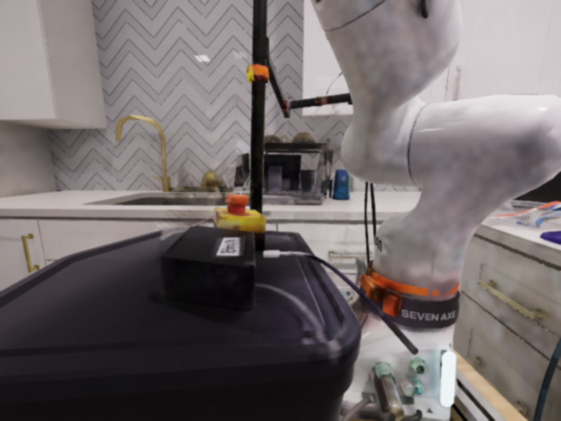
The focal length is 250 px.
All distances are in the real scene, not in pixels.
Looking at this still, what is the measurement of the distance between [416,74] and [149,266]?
1.225ft

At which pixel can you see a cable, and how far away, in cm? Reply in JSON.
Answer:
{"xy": [557, 354], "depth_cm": 41.3}

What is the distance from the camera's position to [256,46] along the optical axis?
54.4cm

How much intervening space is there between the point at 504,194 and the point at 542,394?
1.386 ft

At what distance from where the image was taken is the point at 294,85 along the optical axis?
1.39 m

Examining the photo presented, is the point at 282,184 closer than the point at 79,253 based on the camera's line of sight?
No

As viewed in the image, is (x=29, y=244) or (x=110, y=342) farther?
(x=29, y=244)

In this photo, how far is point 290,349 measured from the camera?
7.36 inches

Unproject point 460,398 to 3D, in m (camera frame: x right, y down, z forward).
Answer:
(0.244, 0.254, 0.339)

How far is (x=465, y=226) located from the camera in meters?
0.29

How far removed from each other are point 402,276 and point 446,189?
121 millimetres

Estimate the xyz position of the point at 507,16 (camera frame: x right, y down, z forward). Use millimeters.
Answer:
(902, -770, 993)

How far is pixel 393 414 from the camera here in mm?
276

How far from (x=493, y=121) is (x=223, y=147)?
4.536ft

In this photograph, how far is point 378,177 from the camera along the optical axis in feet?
1.18

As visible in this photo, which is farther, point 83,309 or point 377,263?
point 377,263

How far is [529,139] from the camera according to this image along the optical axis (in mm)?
226

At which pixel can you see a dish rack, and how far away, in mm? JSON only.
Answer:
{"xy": [293, 197], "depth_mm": 1122}

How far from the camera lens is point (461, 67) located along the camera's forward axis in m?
1.01
